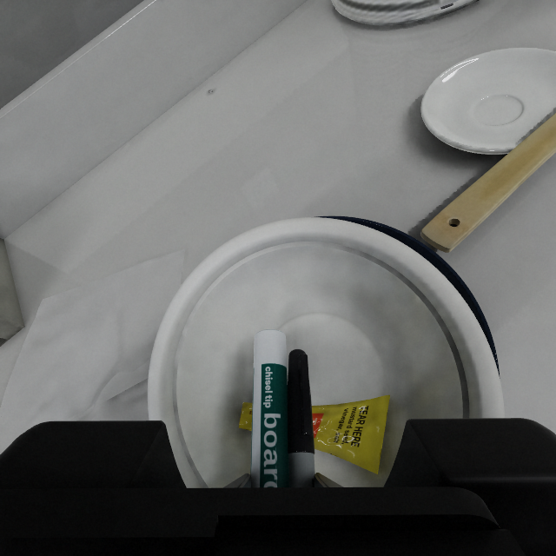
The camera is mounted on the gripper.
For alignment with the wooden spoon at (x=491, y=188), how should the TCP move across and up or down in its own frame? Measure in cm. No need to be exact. right: 15 cm, then up: 12 cm
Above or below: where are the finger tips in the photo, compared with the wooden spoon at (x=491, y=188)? below
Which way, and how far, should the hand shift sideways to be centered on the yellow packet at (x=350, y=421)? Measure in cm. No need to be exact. right: 4 cm
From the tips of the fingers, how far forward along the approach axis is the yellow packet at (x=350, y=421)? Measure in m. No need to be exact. approximately 0.04 m
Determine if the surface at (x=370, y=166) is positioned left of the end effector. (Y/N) N
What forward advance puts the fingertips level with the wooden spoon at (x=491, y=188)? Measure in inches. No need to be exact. approximately 5 in
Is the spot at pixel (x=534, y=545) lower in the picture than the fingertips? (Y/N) Y
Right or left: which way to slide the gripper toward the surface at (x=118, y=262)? left
